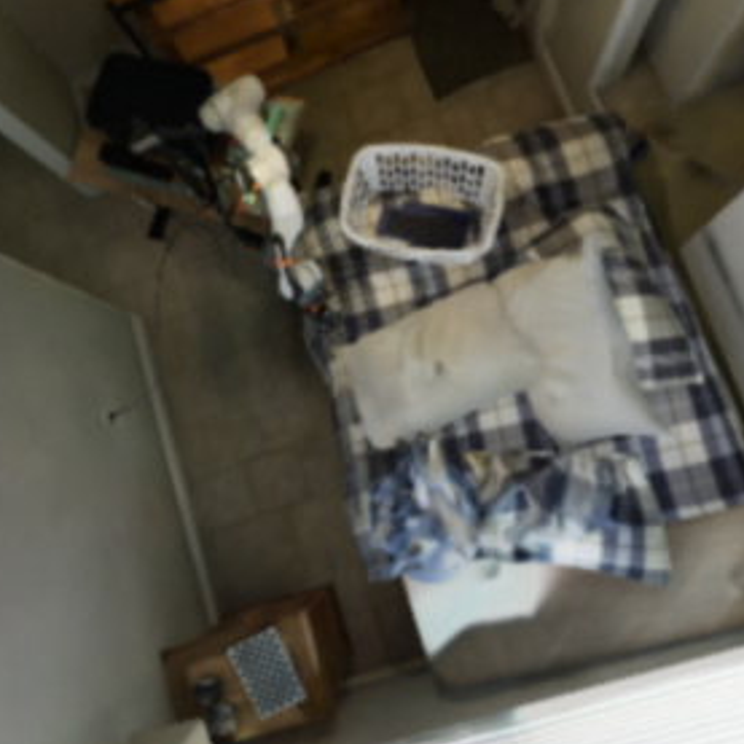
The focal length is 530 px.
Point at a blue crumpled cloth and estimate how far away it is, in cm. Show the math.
Position in the image: (439, 522)
Edge pixels: (424, 433), (424, 582)
Size in the image = 582 − 433 = 149 px
Physical size ≈ 57.2 cm
Depth = focal length × physical size ÷ size in the image = 530 × 57.2 ÷ 149 = 203.5 cm
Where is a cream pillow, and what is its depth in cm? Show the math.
Position in the image: (436, 380)
Edge pixels: (357, 400), (518, 329)
Size in the image = √((518 − 357)² + (400 − 329)²) = 176 px
Physical size ≈ 67.4 cm
Depth = focal length × physical size ÷ size in the image = 530 × 67.4 ÷ 176 = 203.0 cm
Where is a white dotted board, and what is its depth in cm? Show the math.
Position in the image: (256, 662)
Edge pixels: (250, 638), (285, 708)
Size in the image = √((285 − 250)² + (708 − 638)²) = 78 px
Physical size ≈ 30.1 cm
Depth = focal length × physical size ÷ size in the image = 530 × 30.1 ÷ 78 = 204.5 cm
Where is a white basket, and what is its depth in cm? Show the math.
Position in the image: (433, 151)
Edge pixels: (344, 190), (501, 216)
Size in the image = √((501 − 344)² + (216 − 190)²) = 159 px
Physical size ≈ 60.8 cm
Depth = focal length × physical size ÷ size in the image = 530 × 60.8 ÷ 159 = 202.7 cm
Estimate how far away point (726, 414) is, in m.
2.023
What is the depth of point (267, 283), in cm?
302.9
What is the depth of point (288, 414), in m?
2.922
